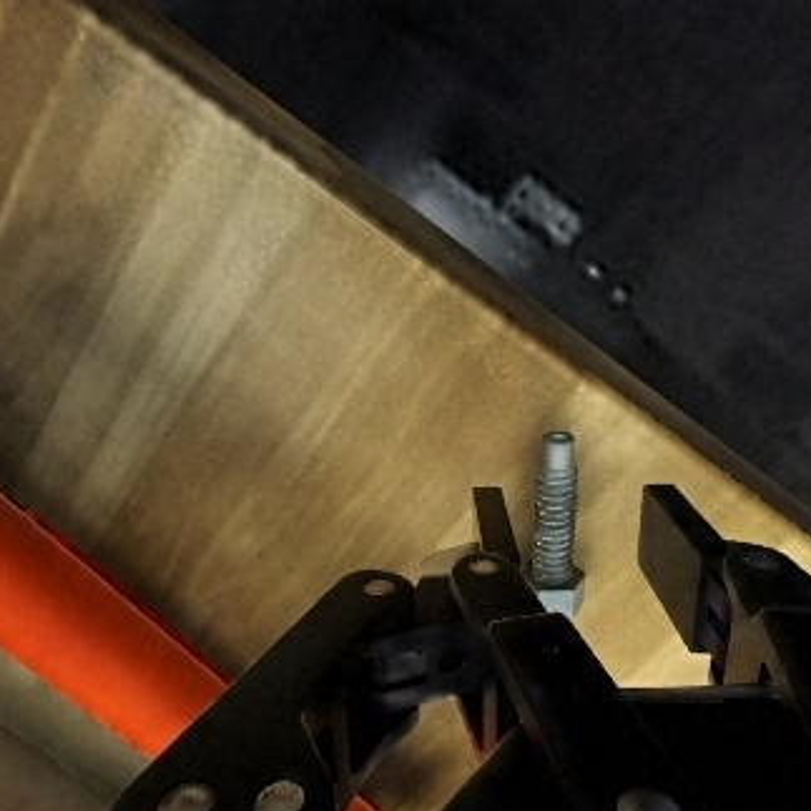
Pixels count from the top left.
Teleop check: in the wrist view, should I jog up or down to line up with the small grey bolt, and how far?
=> up: 0.5 centimetres
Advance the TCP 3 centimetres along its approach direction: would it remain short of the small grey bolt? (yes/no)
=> no
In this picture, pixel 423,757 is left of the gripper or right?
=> left
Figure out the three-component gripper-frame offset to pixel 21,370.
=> left: 13.7 centimetres / up: 3.3 centimetres / forward: 1.8 centimetres
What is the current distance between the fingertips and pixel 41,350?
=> about 13.7 centimetres
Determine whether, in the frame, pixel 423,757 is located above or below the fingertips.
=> below
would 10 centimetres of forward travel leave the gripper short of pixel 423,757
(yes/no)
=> no
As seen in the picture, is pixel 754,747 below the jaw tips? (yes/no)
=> yes
